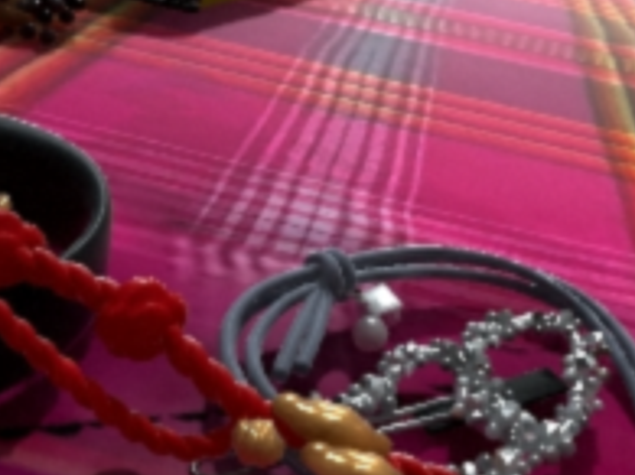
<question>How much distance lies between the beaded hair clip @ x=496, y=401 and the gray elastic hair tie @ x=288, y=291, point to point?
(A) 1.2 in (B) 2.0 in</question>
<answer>(A) 1.2 in</answer>
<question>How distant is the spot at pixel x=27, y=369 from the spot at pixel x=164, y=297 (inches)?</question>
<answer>0.8 in.</answer>
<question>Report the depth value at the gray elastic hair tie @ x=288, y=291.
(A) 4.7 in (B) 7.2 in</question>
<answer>(A) 4.7 in</answer>
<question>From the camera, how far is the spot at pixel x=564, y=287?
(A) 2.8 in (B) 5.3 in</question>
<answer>(B) 5.3 in</answer>
